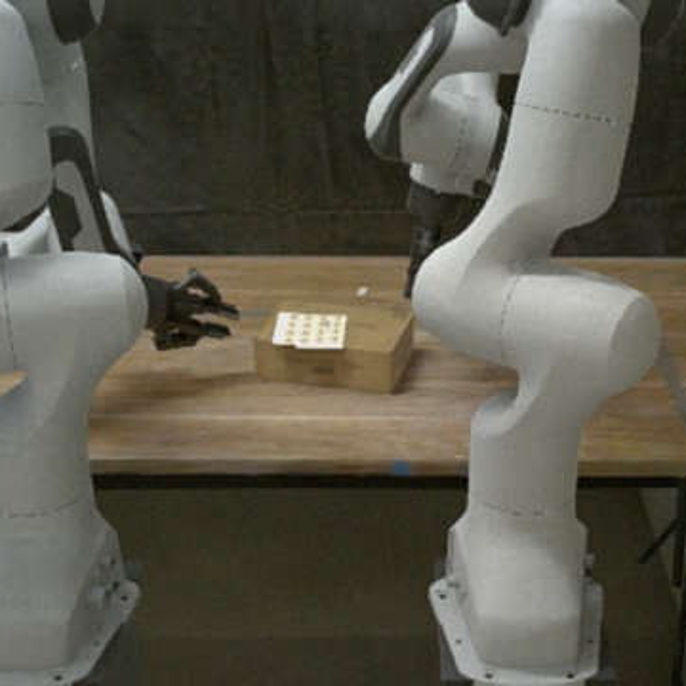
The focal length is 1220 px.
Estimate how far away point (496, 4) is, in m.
1.145
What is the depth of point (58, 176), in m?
1.382
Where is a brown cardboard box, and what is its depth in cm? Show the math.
Pixel: (374, 342)
Edge pixels: (253, 337), (411, 354)
Size in pixels = √((411 - 253)² + (354 - 337)²) = 159 px
Actual size ≈ 23.8 cm
Depth = focal length × actual size / size in pixels = 1220 × 23.8 / 159 = 182.6 cm
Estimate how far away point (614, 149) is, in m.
1.110
